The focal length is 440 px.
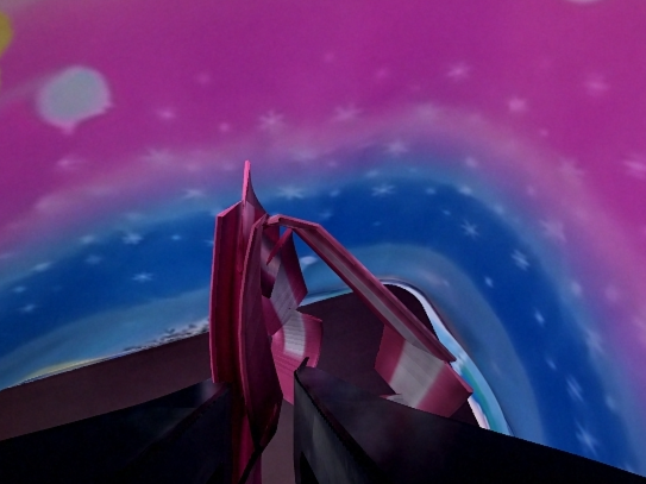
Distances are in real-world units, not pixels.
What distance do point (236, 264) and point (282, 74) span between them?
223 millimetres

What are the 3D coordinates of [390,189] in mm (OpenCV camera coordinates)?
(59, -47, 406)

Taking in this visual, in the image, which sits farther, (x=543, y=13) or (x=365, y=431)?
(x=543, y=13)

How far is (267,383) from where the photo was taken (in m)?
0.085

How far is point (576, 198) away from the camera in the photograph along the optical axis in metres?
0.290

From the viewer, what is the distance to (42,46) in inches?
7.99

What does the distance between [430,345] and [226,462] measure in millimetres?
39

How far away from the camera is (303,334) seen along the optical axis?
155 millimetres

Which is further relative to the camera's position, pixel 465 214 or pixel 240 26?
pixel 465 214

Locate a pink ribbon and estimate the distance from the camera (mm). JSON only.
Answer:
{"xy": [245, 233], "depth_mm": 79}

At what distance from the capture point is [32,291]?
0.347 metres

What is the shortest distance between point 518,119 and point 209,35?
0.658 feet

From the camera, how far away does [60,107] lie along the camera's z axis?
0.232 m

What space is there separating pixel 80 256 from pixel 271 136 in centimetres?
19.3

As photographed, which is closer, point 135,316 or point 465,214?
point 465,214

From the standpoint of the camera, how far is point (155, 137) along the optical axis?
0.288m

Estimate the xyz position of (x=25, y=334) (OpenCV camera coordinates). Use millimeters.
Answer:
(-274, 86, 377)

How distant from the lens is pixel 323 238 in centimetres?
7.2
